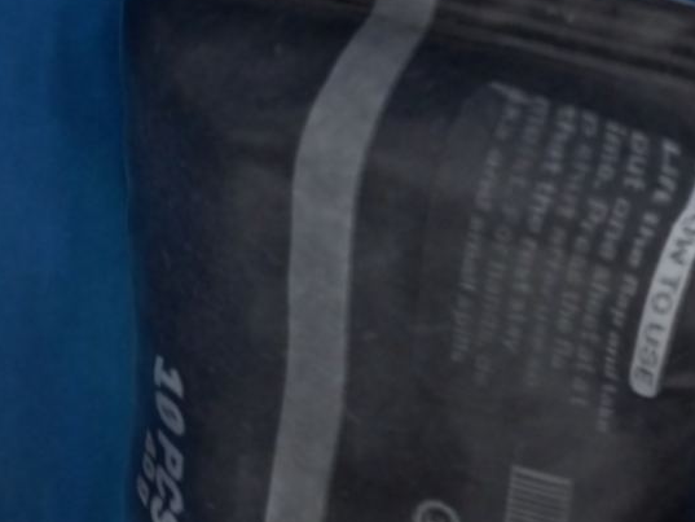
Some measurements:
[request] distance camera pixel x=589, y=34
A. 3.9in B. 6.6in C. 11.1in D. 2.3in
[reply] A. 3.9in
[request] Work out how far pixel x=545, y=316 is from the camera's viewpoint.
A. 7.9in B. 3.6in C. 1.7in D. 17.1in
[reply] B. 3.6in
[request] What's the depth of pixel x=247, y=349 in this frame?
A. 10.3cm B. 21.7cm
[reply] A. 10.3cm
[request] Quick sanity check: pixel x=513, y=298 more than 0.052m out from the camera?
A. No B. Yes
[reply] B. Yes
